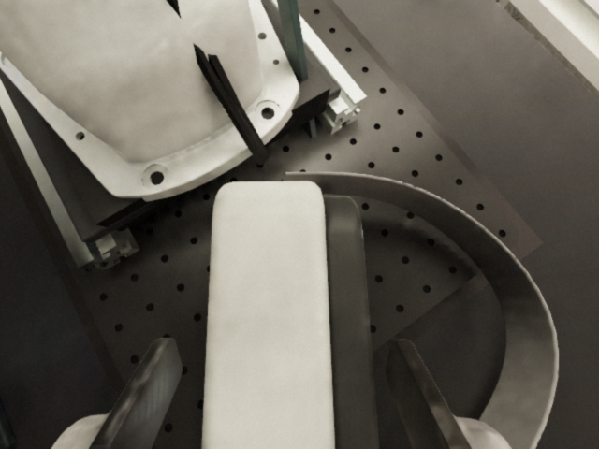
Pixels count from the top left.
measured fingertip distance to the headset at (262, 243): 39mm
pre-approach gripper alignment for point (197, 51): Left: 38mm / up: 114mm
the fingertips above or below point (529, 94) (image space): Below
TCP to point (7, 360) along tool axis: 45mm
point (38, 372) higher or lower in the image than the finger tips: Lower
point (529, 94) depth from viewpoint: 232mm
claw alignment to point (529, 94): Right: 228mm / up: 106mm
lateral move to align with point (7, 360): Left: 209mm
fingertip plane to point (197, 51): 48mm
